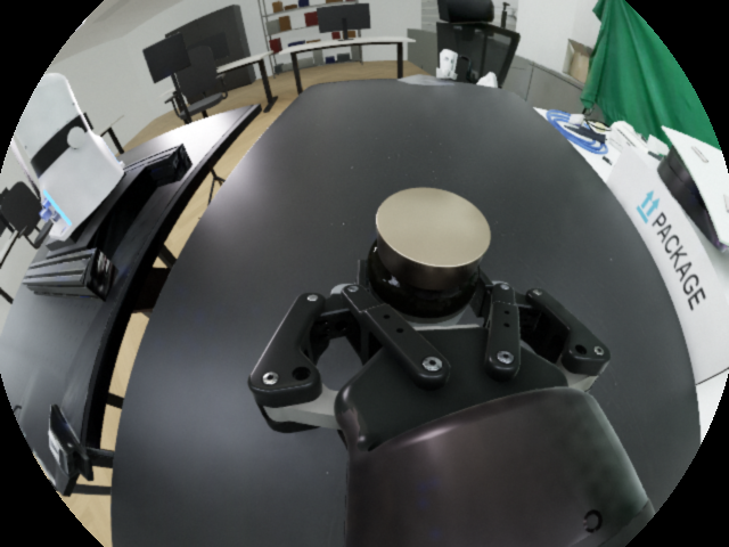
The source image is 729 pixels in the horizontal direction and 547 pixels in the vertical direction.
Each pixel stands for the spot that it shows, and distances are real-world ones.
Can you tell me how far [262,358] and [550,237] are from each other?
0.32 metres

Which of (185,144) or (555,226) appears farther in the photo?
(185,144)

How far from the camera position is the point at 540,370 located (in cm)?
7.2

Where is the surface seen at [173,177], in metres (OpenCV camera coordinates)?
(-0.335, -0.169, 0.350)

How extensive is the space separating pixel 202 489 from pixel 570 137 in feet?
3.10

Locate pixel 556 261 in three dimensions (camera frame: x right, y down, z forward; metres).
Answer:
(0.215, -0.013, 0.236)

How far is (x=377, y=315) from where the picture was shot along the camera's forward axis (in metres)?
0.10

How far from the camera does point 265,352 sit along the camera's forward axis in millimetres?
83

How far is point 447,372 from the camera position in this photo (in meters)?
0.07

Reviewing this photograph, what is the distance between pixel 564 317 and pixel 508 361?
0.172 feet

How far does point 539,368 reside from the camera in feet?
0.24

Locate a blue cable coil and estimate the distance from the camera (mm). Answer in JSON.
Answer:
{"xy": [566, 133], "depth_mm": 494}

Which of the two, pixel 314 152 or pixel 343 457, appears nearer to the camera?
pixel 343 457

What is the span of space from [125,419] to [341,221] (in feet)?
1.08

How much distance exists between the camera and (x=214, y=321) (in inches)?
8.67

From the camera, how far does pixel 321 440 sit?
16.1cm

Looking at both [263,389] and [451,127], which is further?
[451,127]

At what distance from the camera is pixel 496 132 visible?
41.7cm
